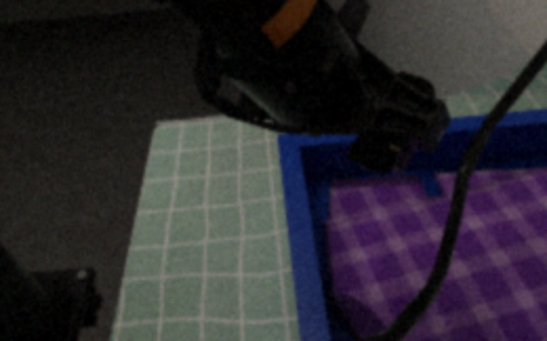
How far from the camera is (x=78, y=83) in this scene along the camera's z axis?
2.01m

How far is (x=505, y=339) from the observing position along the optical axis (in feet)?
1.23

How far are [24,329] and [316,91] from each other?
0.31 m

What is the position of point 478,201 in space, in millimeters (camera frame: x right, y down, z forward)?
(208, 29, 464)

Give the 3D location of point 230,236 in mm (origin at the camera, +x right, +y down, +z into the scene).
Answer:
(-47, 68, 481)

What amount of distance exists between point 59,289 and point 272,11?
34.5 centimetres

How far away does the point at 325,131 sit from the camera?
6.25 inches

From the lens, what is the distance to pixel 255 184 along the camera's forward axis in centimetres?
52.9

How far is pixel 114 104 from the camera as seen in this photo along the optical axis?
1885 mm

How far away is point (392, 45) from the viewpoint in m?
1.51

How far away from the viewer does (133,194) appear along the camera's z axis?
5.034ft

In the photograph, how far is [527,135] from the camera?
493 mm

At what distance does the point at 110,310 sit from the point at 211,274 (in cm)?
93.2

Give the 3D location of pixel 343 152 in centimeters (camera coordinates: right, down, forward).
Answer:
(7.5, -2.2, 49.2)

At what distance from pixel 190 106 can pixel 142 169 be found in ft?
1.21

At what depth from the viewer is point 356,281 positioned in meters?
0.42
